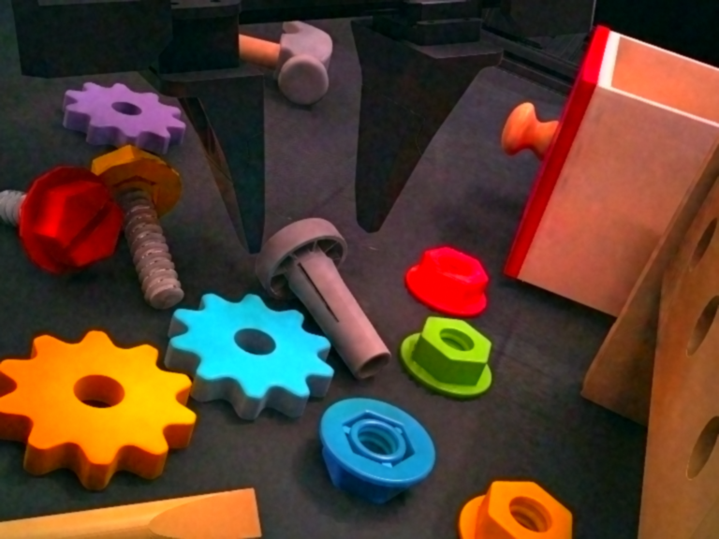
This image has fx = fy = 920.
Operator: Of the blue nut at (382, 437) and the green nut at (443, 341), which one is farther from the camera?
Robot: green nut
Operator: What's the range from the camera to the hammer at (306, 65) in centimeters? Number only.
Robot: 48.7
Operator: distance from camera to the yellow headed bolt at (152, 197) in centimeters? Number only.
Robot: 33.2
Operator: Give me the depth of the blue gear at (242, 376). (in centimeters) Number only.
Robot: 27.4
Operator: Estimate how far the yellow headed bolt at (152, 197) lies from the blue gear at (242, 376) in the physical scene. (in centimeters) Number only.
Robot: 9.1
